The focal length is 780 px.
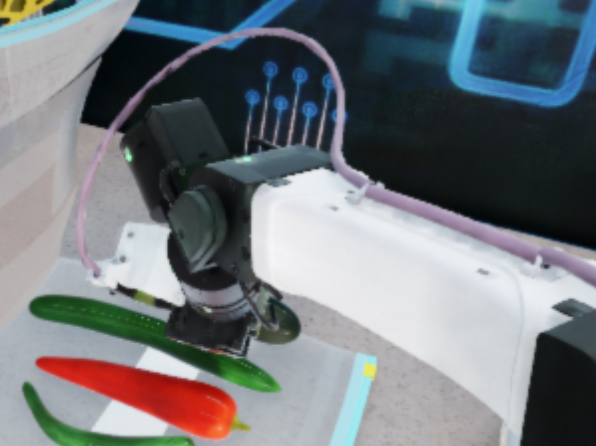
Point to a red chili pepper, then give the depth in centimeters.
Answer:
(158, 391), 59.4 centimeters

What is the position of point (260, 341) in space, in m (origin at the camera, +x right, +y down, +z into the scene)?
(-0.033, 0.103, 0.669)

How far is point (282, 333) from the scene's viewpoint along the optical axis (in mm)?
661

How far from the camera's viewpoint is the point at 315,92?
3.100 ft

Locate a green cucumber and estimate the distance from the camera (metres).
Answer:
[106, 315], 0.656 metres

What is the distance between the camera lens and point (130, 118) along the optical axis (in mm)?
1038

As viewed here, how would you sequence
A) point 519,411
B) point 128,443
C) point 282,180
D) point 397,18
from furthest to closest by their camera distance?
1. point 397,18
2. point 128,443
3. point 282,180
4. point 519,411

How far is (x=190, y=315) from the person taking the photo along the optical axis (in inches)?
22.75

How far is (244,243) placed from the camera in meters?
0.409

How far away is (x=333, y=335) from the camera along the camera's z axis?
2.400 ft

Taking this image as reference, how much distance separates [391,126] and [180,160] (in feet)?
1.641

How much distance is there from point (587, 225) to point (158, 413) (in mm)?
562

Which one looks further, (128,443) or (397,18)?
(397,18)

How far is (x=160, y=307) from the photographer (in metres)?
0.693

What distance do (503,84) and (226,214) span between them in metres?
0.546

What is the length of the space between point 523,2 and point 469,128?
0.143m

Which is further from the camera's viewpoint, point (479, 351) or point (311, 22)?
point (311, 22)

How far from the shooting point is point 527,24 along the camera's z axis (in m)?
0.846

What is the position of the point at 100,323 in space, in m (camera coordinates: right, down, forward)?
(-0.172, 0.088, 0.657)
